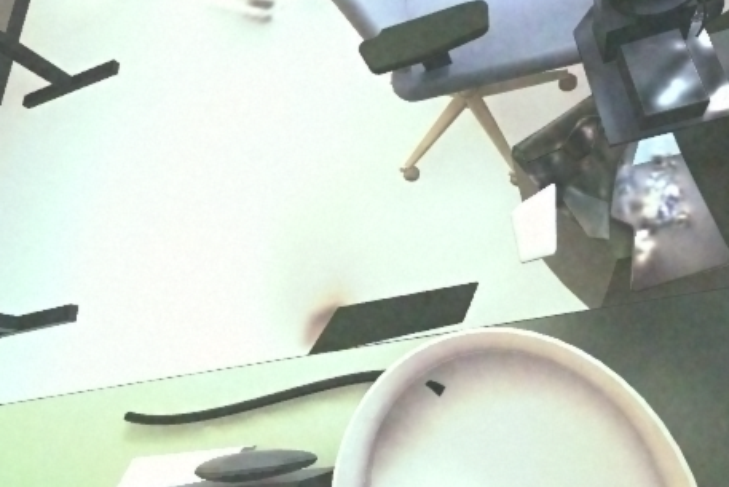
To grasp the small white slab, what opening width is needed, in mm? Answer: 35
How long is the small white slab, in mm? Answer: 54
